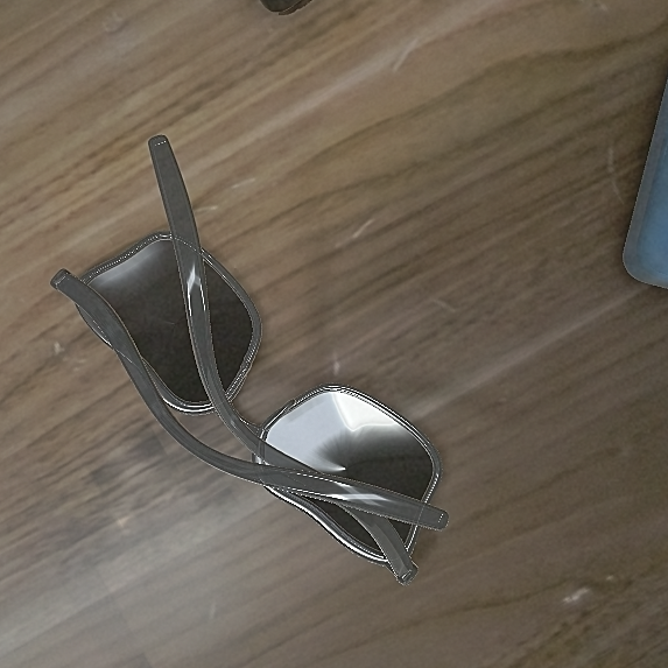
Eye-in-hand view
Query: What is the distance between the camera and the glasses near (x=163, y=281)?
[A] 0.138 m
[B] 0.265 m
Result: [B] 0.265 m
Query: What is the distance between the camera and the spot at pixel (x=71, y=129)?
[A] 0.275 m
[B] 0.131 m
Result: [A] 0.275 m
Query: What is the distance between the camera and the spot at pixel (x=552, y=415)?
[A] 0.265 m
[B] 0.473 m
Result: [A] 0.265 m
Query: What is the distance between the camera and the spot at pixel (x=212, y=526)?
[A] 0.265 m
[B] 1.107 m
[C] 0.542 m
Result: [A] 0.265 m
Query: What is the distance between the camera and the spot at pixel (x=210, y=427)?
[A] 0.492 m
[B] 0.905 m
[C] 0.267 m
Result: [C] 0.267 m
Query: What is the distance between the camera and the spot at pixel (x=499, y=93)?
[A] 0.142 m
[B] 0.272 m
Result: [B] 0.272 m
